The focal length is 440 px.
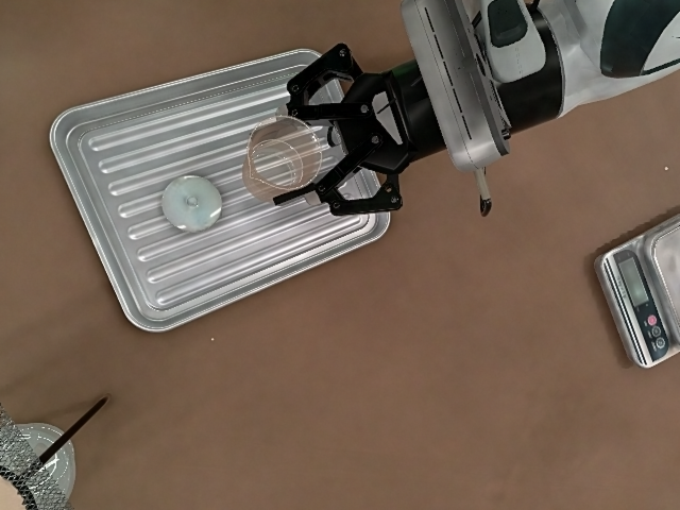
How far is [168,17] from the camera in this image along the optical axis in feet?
1.321

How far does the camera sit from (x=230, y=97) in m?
0.412

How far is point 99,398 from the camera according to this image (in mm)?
363

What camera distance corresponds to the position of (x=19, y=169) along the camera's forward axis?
14.08 inches

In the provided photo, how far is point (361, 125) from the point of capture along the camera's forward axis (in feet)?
1.155

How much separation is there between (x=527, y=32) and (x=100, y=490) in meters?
0.468

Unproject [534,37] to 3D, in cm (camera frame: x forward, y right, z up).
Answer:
(28.8, 12.8, 14.2)

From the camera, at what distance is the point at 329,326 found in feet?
1.403

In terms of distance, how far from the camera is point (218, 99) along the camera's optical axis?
0.408 m

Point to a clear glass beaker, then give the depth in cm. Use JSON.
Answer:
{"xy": [286, 145], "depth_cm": 38.6}

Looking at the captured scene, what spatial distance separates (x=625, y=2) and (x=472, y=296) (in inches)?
12.05

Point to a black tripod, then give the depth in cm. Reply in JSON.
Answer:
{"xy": [96, 409], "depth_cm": 33.5}

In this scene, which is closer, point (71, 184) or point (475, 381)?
point (71, 184)

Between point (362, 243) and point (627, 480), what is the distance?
1.438 ft

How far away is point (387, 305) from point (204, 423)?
0.202 metres

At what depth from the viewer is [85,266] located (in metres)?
0.367

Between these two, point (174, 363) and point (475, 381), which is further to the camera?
point (475, 381)

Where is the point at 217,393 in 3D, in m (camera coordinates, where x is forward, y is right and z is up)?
(0.391, -0.109, -0.123)

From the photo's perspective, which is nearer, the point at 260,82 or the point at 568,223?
the point at 260,82
